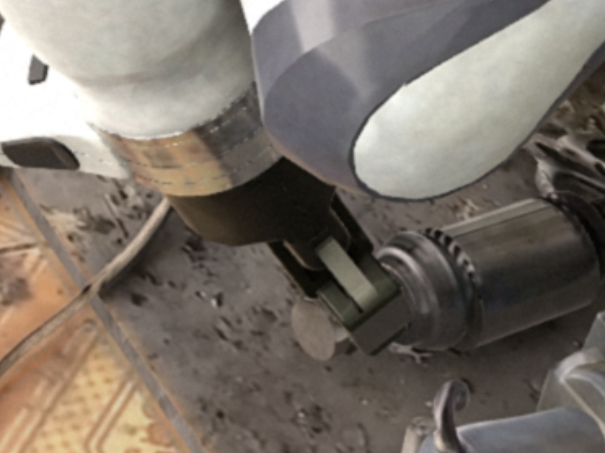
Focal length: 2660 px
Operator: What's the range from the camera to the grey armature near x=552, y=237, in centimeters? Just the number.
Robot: 119.9
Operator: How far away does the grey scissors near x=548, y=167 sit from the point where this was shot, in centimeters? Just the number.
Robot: 130.6
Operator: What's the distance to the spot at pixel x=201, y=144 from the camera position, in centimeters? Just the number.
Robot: 96.4
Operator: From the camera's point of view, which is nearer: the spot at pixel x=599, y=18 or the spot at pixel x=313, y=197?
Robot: spot at pixel x=599, y=18
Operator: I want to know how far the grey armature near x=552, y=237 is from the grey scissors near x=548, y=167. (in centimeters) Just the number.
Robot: 11.3
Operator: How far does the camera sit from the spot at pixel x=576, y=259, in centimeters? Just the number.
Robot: 120.0
